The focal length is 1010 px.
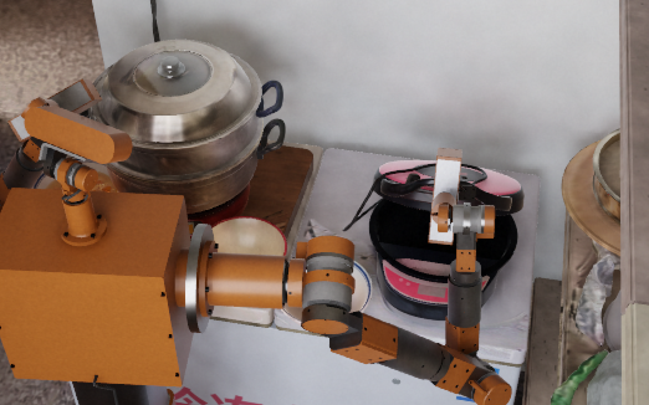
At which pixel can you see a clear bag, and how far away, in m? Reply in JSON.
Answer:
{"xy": [591, 307], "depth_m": 2.043}

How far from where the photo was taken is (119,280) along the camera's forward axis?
1438 mm

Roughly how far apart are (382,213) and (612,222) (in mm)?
494

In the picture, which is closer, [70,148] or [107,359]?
[70,148]

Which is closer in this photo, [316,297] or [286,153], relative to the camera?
[316,297]

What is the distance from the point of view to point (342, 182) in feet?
7.860

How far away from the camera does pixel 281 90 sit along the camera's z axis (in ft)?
6.875

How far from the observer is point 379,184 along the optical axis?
2.082 m

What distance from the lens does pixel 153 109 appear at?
77.25 inches

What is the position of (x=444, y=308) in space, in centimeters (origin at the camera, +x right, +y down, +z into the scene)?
(24.3, 21.5, 203.3)

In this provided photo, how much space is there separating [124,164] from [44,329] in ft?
1.856

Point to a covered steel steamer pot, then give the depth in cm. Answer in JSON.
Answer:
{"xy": [228, 150], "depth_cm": 202.4}

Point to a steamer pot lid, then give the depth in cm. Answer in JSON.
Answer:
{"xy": [165, 93], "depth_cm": 199.0}

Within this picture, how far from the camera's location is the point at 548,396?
2424 mm

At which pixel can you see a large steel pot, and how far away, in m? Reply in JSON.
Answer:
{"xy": [216, 185], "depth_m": 2.059}

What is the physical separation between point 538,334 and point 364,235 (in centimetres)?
60.6

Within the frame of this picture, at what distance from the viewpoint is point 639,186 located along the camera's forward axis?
1.608 m

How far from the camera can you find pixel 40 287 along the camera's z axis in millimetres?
1461

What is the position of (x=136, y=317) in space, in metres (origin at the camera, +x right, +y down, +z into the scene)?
(-0.277, 0.169, 1.492)

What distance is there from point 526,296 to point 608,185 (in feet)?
0.946

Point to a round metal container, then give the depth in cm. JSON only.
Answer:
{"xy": [609, 206], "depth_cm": 208.3}

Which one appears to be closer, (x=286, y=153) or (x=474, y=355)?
(x=474, y=355)
